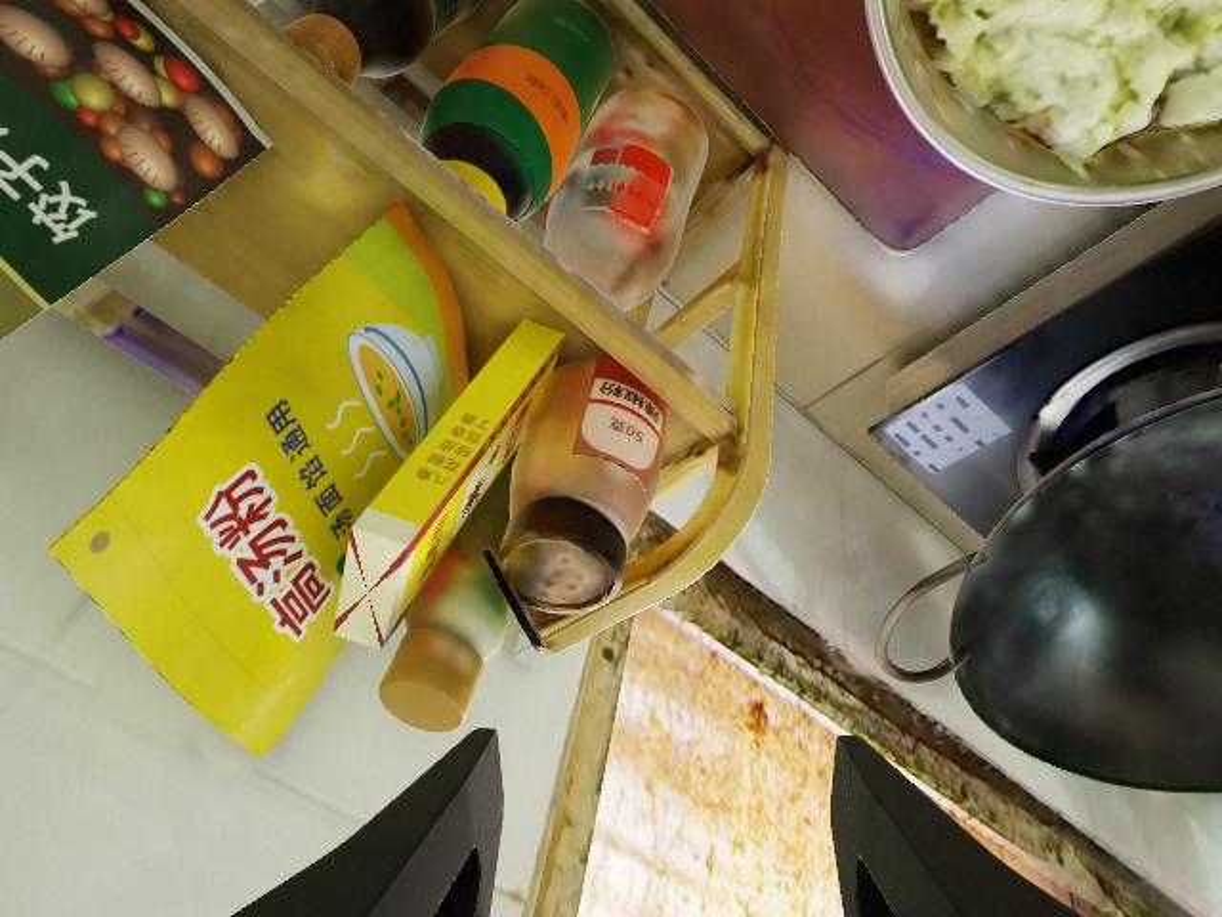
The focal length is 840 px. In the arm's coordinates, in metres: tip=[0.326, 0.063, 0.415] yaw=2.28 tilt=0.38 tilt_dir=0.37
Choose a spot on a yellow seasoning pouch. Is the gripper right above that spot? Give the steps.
Yellow seasoning pouch: at (291, 472)
Going straight down, the gripper lands: above the image
Offset right in the image ≈ -0.149 m
Offset up in the image ≈ -0.089 m
Image right, in the arm's axes = (cos(yaw), sin(yaw)) = (cos(2.28), sin(2.28)) = (-0.651, 0.759)
Image up, in the arm's axes = (-sin(yaw), cos(yaw)) = (-0.759, -0.651)
Move = offset right × image right + offset up × image up = -0.149 × (-0.651, 0.759) + (-0.089) × (-0.759, -0.651) = (0.165, -0.055) m
Target = tip + move = (0.326, 0.063) + (0.165, -0.055) = (0.491, 0.008) m
Distance to move = √(0.165² + (-0.055)²) = 0.174 m
Lined up (within 0.02 m)? 0.174 ≥ 0.02, so no
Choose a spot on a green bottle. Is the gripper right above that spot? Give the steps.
Green bottle: at (535, 56)
Going straight down, the gripper lands: above the image
Offset right in the image ≈ -0.128 m
Offset up in the image ≈ -0.045 m
Image right, in the arm's axes = (cos(yaw), sin(yaw)) = (cos(2.28), sin(2.28)) = (-0.651, 0.759)
Image up, in the arm's axes = (-sin(yaw), cos(yaw)) = (-0.759, -0.651)
Move = offset right × image right + offset up × image up = -0.128 × (-0.651, 0.759) + (-0.045) × (-0.759, -0.651) = (0.117, -0.068) m
Target = tip + move = (0.326, 0.063) + (0.117, -0.068) = (0.443, -0.005) m
Distance to move = √(0.117² + (-0.068)²) = 0.135 m
Lined up (within 0.02 m)? 0.135 ≥ 0.02, so no
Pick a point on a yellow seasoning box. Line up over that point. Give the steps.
Yellow seasoning box: at (384, 558)
Going straight down, the gripper lands: above the image
Offset right in the image ≈ -0.110 m
Offset up in the image ≈ -0.105 m
Image right, in the arm's axes = (cos(yaw), sin(yaw)) = (cos(2.28), sin(2.28)) = (-0.651, 0.759)
Image up, in the arm's axes = (-sin(yaw), cos(yaw)) = (-0.759, -0.651)
Move = offset right × image right + offset up × image up = -0.110 × (-0.651, 0.759) + (-0.105) × (-0.759, -0.651) = (0.151, -0.015) m
Target = tip + move = (0.326, 0.063) + (0.151, -0.015) = (0.477, 0.048) m
Distance to move = √(0.151² + (-0.015)²) = 0.152 m
Lined up to begin with (within 0.02 m)? 0.152 ≥ 0.02, so no
